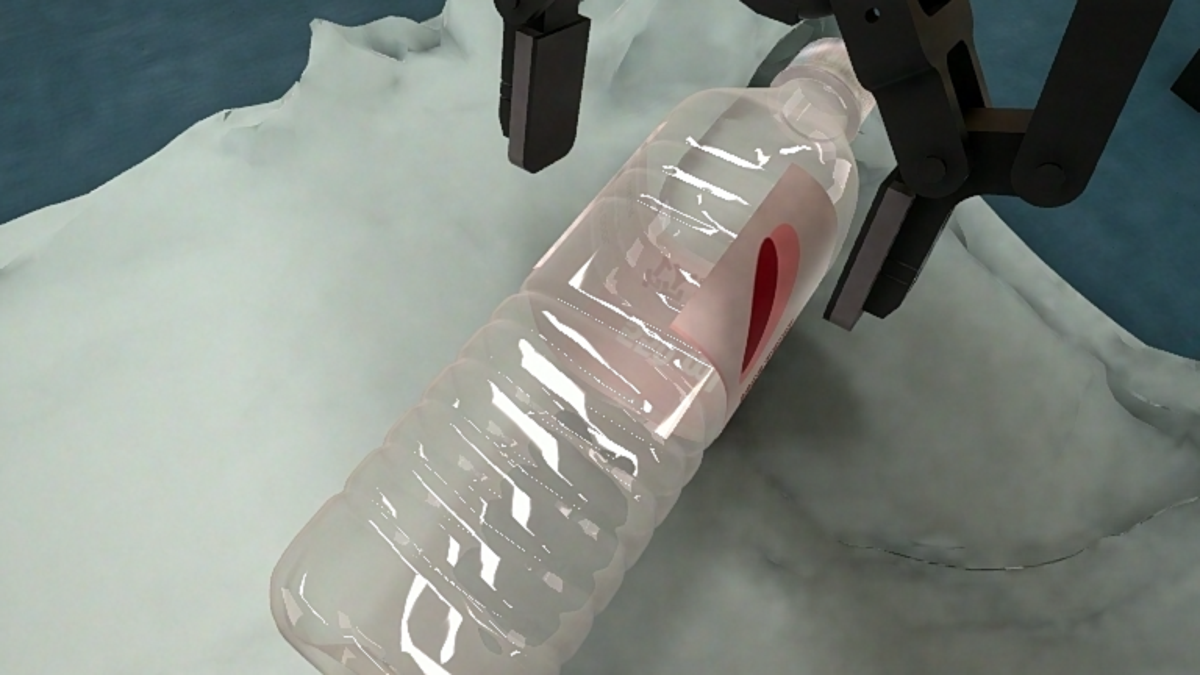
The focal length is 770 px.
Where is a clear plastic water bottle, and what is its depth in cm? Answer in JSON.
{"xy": [507, 524], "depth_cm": 15.6}
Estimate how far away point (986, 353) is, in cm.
23.8
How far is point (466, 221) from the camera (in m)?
0.277
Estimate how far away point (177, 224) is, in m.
0.287
